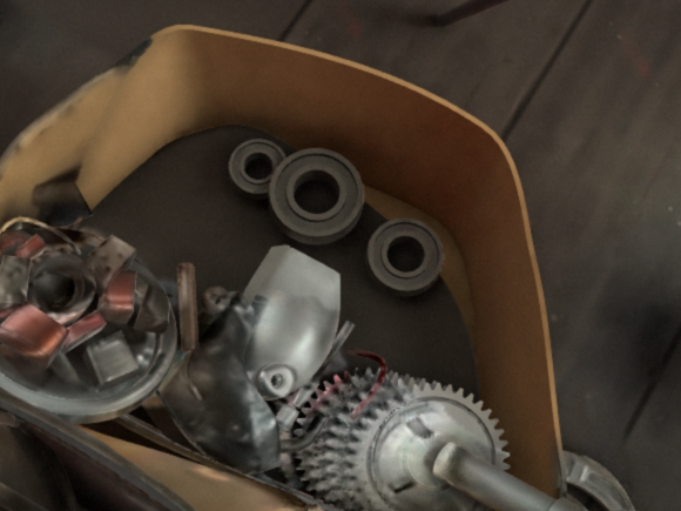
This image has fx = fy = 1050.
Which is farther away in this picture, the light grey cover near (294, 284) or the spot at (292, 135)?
the spot at (292, 135)
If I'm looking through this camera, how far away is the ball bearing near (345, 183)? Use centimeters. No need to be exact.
roughly 61 cm
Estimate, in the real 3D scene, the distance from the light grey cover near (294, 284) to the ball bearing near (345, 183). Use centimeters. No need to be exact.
roughly 9 cm
